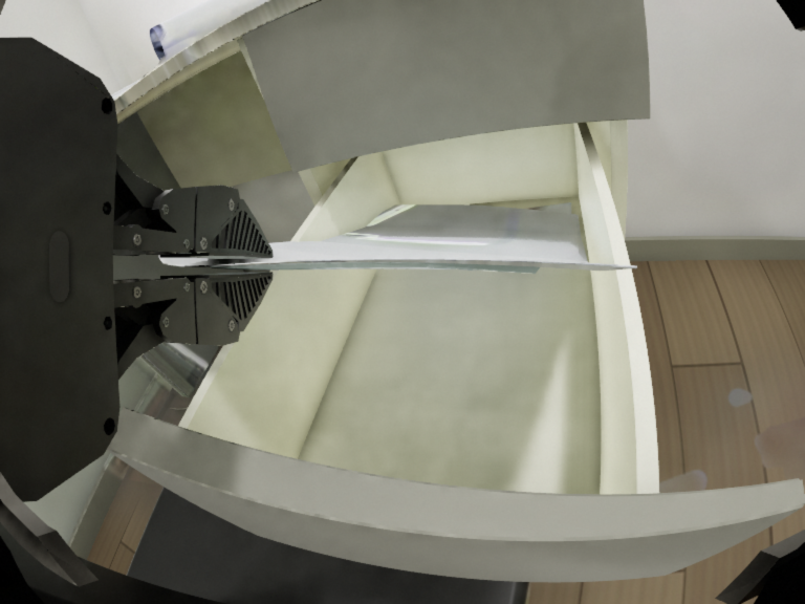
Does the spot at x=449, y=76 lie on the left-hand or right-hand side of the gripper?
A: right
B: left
A
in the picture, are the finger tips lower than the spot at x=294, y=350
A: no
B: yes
A
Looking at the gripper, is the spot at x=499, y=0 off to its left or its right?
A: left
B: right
B
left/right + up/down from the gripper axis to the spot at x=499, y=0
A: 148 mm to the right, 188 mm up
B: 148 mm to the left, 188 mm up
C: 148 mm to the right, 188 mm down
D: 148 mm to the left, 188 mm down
A
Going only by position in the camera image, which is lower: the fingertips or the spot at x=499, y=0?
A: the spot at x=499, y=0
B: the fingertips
B
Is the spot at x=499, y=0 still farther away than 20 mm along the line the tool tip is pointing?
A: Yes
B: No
A
